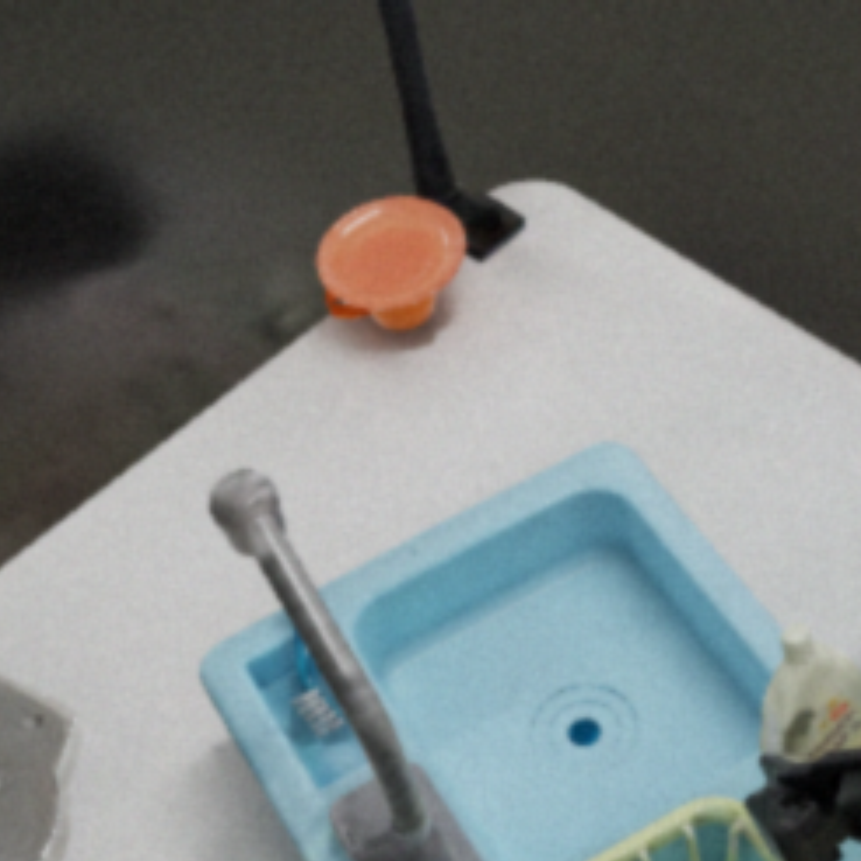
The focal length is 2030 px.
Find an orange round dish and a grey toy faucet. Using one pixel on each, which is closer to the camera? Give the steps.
Orange round dish: pixel (425, 257), depth ≈ 131.2 cm
Grey toy faucet: pixel (386, 845), depth ≈ 94.0 cm
Compare the depths: 94.0 < 131.2
Closer: grey toy faucet
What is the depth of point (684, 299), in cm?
132.6
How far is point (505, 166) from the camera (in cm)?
251.0
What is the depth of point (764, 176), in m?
2.451
